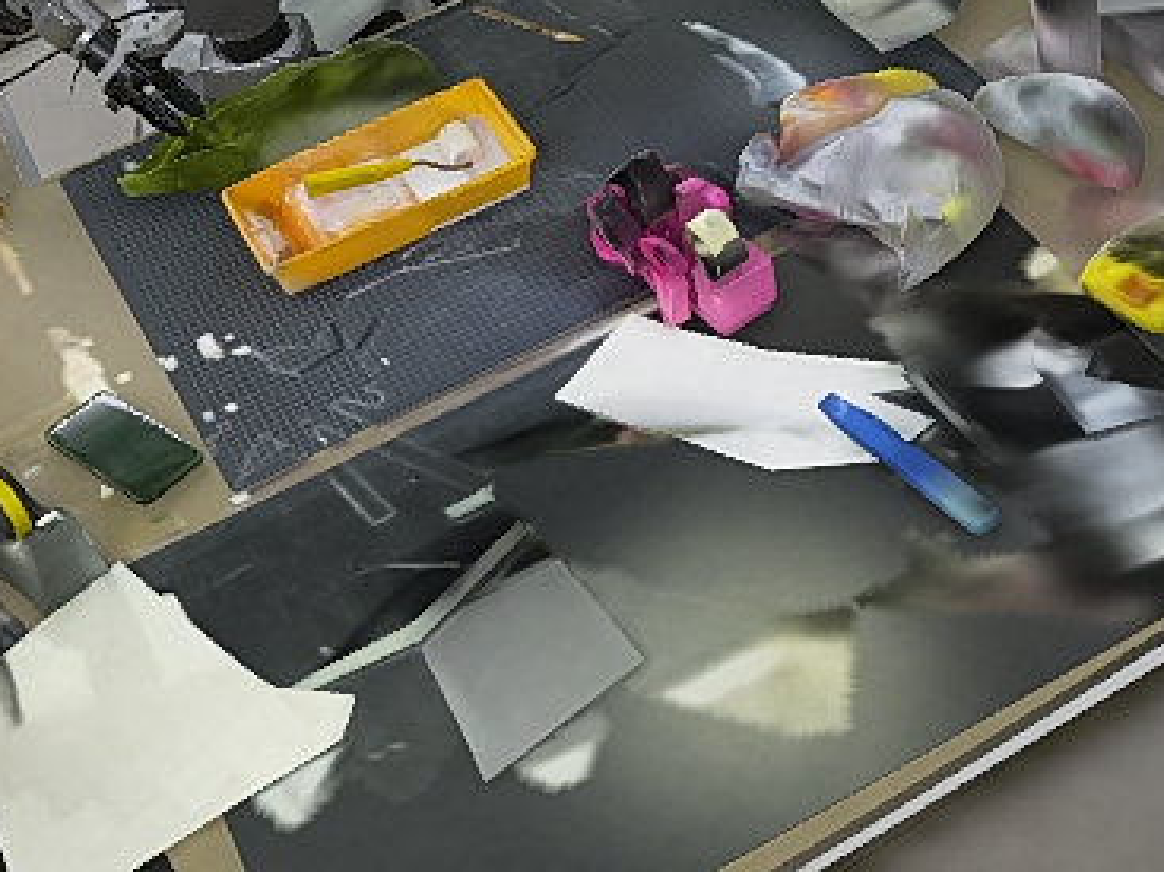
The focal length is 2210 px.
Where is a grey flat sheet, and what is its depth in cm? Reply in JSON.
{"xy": [518, 692], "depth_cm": 182.7}
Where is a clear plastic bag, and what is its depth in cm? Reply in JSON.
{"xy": [934, 137], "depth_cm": 220.1}
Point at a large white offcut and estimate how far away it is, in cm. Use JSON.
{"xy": [80, 759], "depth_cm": 184.4}
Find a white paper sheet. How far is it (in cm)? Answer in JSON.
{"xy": [642, 359], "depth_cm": 211.0}
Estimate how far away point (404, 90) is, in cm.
247.5
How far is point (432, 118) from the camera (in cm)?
240.2
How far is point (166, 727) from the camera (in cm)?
185.6
